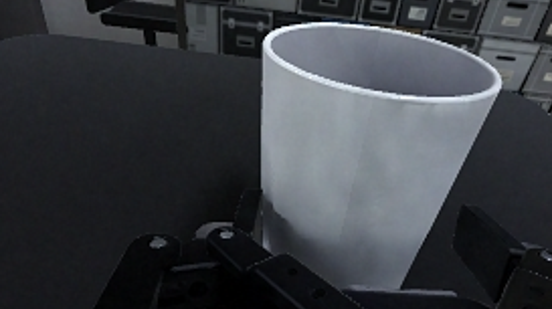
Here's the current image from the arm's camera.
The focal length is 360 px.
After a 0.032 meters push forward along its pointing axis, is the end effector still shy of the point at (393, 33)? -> no
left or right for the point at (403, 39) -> right
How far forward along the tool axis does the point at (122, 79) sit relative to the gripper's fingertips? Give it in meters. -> around 0.253 meters
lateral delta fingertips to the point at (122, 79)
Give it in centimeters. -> 21.3 centimeters left
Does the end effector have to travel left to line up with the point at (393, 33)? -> no
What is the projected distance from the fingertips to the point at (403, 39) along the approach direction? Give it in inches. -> around 0.6 inches
